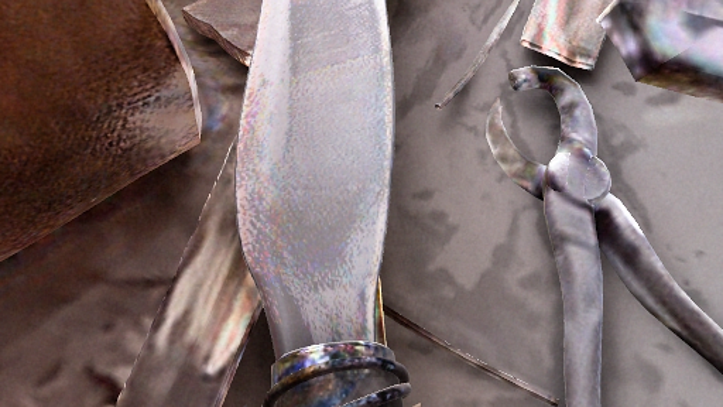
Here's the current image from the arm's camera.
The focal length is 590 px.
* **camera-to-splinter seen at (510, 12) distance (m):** 0.243
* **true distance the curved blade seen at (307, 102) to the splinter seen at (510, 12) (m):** 0.104
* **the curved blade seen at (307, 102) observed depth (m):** 0.193
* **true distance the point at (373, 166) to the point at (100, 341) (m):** 0.102
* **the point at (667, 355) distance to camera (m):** 0.190
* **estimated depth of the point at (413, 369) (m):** 0.187
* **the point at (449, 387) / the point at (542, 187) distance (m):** 0.077
